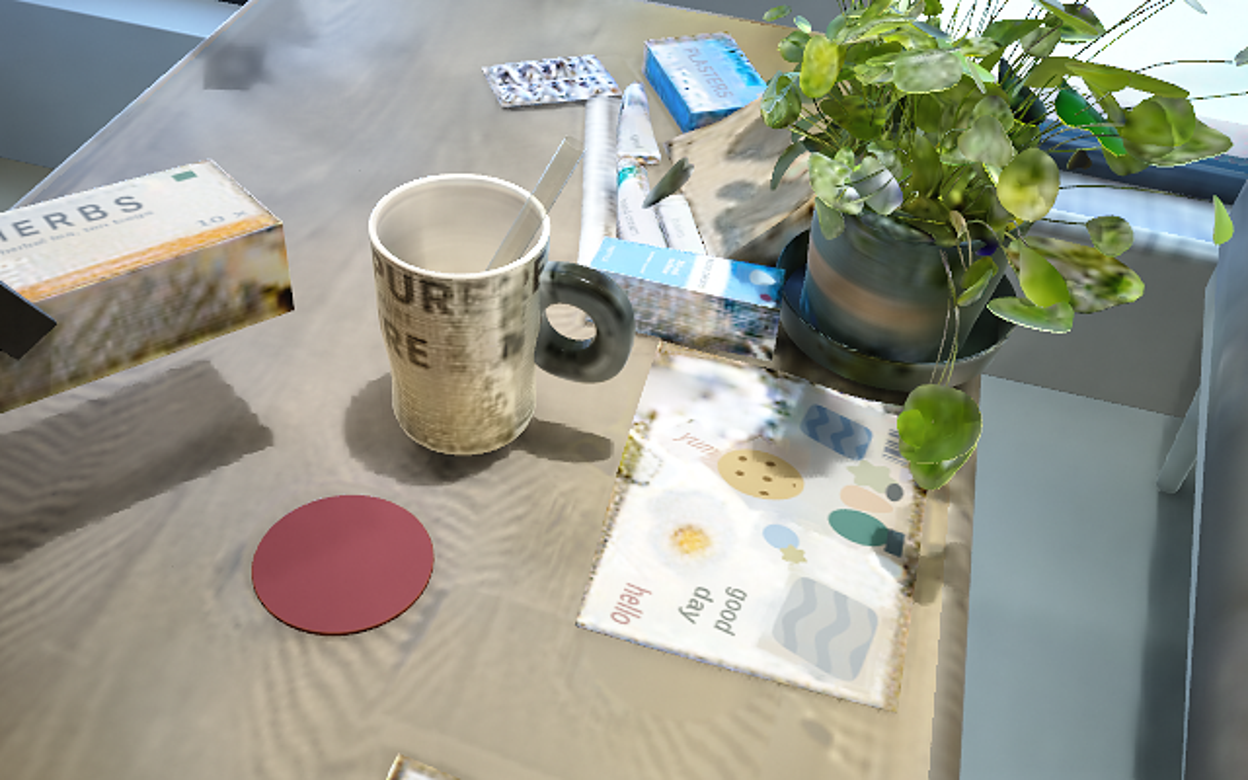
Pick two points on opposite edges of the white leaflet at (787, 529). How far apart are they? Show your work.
Actual size ≈ 16.6 cm
Edges: (614, 482), (918, 565)
Size in pixels = sqrt((918 - 614)^2 + (565 - 482)^2) = 315 px
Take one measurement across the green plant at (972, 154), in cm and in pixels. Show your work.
Actual size ≈ 20.9 cm
Edges: (845, 6), (1105, 309)
Size in pixels = sqrt((1105 - 845)^2 + (309 - 6)^2) = 399 px
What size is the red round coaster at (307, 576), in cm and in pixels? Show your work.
Actual size ≈ 8.8 cm
Edges: (252, 565), (432, 565)
Size in pixels = 432 - 252 = 180 px
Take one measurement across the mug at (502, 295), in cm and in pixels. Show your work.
Actual size ≈ 13.9 cm
Edges: (483, 175), (524, 427)
Size in pixels = sqrt((524 - 483)^2 + (427 - 175)^2) = 255 px
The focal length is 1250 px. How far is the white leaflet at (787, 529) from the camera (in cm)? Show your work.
Distance = focal length * actual size / size in pixels = 1250 * 16.6 / 315 = 65.9 cm
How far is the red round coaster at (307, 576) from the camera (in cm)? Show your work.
Distance = focal length * actual size / size in pixels = 1250 * 8.8 / 180 = 61.1 cm
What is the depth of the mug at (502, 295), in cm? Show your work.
Distance = focal length * actual size / size in pixels = 1250 * 13.9 / 255 = 68.1 cm
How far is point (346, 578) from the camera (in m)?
0.62
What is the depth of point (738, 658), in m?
0.60
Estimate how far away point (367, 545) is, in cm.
63.3
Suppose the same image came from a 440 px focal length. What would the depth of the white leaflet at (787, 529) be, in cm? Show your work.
Distance = focal length * actual size / size in pixels = 440 * 16.6 / 315 = 23.2 cm
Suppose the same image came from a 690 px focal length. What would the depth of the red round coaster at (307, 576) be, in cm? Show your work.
Distance = focal length * actual size / size in pixels = 690 * 8.8 / 180 = 33.7 cm
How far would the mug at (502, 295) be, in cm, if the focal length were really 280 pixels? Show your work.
Distance = focal length * actual size / size in pixels = 280 * 13.9 / 255 = 15.3 cm
